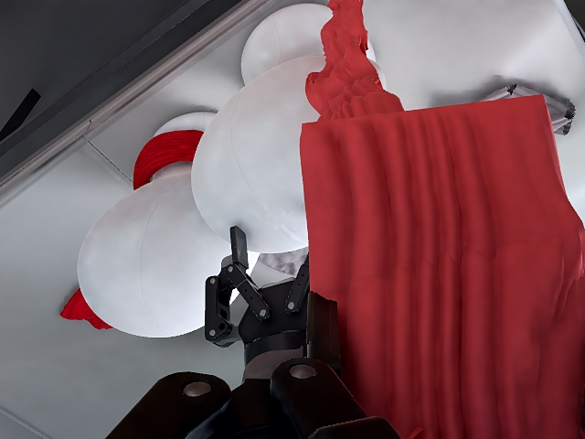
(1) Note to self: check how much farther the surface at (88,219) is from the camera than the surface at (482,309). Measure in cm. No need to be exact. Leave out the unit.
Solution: 85
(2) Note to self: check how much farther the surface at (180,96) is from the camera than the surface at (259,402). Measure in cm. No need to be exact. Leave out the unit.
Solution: 73
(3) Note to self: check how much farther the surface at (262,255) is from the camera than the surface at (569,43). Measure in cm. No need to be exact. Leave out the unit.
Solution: 23
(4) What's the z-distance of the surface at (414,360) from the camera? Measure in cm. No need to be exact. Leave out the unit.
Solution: 14
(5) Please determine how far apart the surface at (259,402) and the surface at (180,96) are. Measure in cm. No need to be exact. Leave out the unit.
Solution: 77
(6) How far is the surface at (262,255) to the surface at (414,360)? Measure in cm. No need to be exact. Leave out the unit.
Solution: 88
